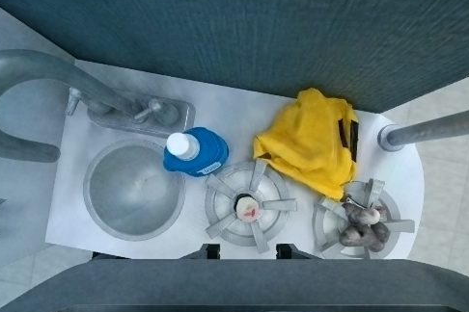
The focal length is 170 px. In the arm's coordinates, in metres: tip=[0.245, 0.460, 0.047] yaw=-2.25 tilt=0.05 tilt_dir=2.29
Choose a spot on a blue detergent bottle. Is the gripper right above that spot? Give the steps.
Blue detergent bottle: pixel (210, 151)
Going straight down, the gripper lands at: (245, 218)
Error right in the picture ≈ -0.037 m
Error up in the picture ≈ 0.091 m
Picture right, in the arm's axes = (cos(yaw), sin(yaw)) = (cos(-2.25), sin(-2.25)) = (-0.628, -0.778)
Picture up, in the arm's axes = (-sin(yaw), cos(yaw)) = (0.778, -0.628)
Move = error right × picture right + error up × picture up = -0.037 × (-0.628, -0.778) + 0.091 × (0.778, -0.628) = (0.094, -0.028) m
Target = tip + move = (0.245, 0.460) + (0.094, -0.028) = (0.339, 0.432) m
Distance to move = √(0.094² + (-0.028)²) = 0.098 m
Lined up (within 0.02 m)? 0.098 ≥ 0.02, so no
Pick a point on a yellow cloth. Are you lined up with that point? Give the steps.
Yellow cloth: pixel (321, 145)
Going straight down, the gripper lands at: (245, 218)
Error right in the picture ≈ 0.093 m
Error up in the picture ≈ 0.102 m
Picture right, in the arm's axes = (cos(yaw), sin(yaw)) = (cos(-2.25), sin(-2.25)) = (-0.628, -0.778)
Picture up, in the arm's axes = (-sin(yaw), cos(yaw)) = (0.778, -0.628)
Move = error right × picture right + error up × picture up = 0.093 × (-0.628, -0.778) + 0.102 × (0.778, -0.628) = (0.021, -0.136) m
Target = tip + move = (0.245, 0.460) + (0.021, -0.136) = (0.266, 0.324) m
Distance to move = √(0.021² + (-0.136)²) = 0.138 m
Lined up (within 0.02 m)? 0.138 ≥ 0.02, so no
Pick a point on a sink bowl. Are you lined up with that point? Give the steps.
Sink bowl: pixel (152, 204)
Going straight down, the gripper lands at: (245, 218)
Error right in the picture ≈ -0.174 m
Error up in the picture ≈ 0.005 m
Picture right, in the arm's axes = (cos(yaw), sin(yaw)) = (cos(-2.25), sin(-2.25)) = (-0.628, -0.778)
Picture up, in the arm's axes = (-sin(yaw), cos(yaw)) = (0.778, -0.628)
Move = error right × picture right + error up × picture up = -0.174 × (-0.628, -0.778) + 0.005 × (0.778, -0.628) = (0.113, 0.132) m
Target = tip + move = (0.245, 0.460) + (0.113, 0.132) = (0.358, 0.592) m
Distance to move = √(0.113² + 0.132²) = 0.174 m
Lined up (within 0.02 m)? 0.174 ≥ 0.02, so no
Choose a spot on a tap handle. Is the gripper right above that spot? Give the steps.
Tap handle: pixel (165, 109)
Going straight down, the gripper lands at: (245, 218)
Error right in the picture ≈ -0.104 m
Error up in the picture ≈ 0.149 m
Picture right, in the arm's axes = (cos(yaw), sin(yaw)) = (cos(-2.25), sin(-2.25)) = (-0.628, -0.778)
Picture up, in the arm's axes = (-sin(yaw), cos(yaw)) = (0.778, -0.628)
Move = error right × picture right + error up × picture up = -0.104 × (-0.628, -0.778) + 0.149 × (0.778, -0.628) = (0.181, -0.013) m
Target = tip + move = (0.245, 0.460) + (0.181, -0.013) = (0.426, 0.447) m
Distance to move = √(0.181² + (-0.013)²) = 0.181 m
Lined up (within 0.02 m)? 0.181 ≥ 0.02, so no
